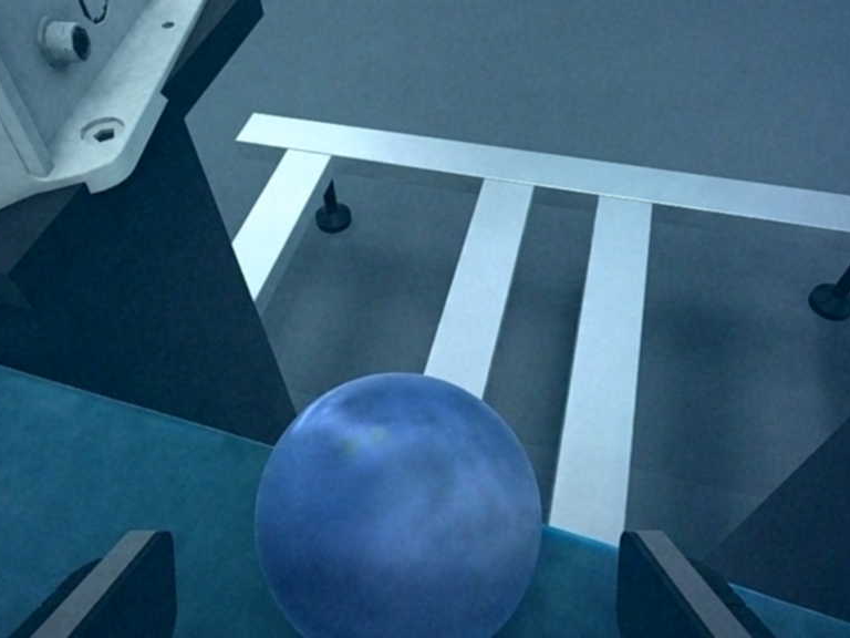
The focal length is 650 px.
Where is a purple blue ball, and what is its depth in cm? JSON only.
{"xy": [385, 461], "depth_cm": 11.9}
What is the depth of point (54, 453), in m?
0.194
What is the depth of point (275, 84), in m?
1.574
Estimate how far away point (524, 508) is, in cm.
12.7
